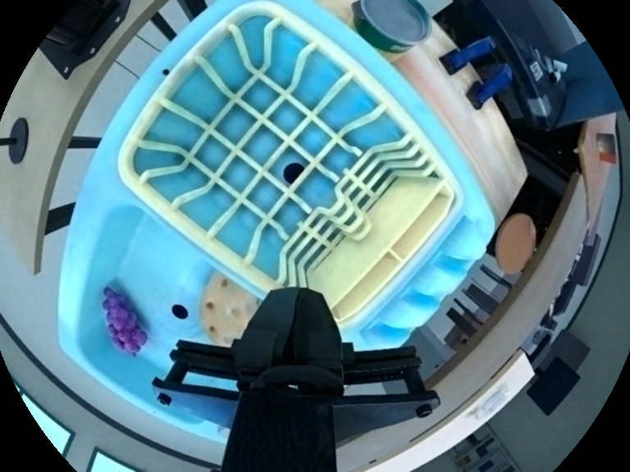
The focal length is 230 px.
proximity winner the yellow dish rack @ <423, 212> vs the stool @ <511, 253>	the yellow dish rack
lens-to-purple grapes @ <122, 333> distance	148mm
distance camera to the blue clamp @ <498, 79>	155mm
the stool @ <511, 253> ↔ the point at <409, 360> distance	969mm
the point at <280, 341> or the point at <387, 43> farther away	the point at <387, 43>
